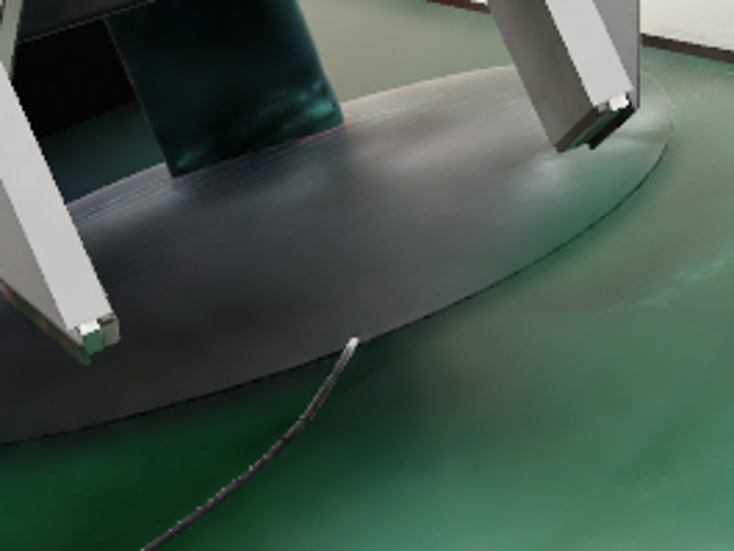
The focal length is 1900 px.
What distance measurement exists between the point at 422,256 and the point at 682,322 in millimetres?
88

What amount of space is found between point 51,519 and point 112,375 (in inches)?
2.37

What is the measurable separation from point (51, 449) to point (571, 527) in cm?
16.1

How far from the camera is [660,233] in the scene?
437 mm

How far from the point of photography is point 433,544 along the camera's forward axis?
33.6cm

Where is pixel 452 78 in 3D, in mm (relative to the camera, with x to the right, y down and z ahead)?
(27, -62, 604)

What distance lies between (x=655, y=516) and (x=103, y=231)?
0.264 metres

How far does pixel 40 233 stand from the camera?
244 mm

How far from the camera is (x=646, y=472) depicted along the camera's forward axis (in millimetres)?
334

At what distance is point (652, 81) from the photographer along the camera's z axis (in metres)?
0.541

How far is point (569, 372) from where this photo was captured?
38.4 centimetres

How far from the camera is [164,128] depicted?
0.565 metres

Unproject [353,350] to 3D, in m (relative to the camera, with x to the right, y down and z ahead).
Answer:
(-0.003, 0.017, 0.428)

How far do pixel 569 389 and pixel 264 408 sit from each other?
0.078 metres

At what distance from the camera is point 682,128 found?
501 mm

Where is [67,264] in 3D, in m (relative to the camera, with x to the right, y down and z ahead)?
(-0.038, -0.001, 0.244)

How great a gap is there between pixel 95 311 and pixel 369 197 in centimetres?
25.5

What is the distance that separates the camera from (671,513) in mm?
317
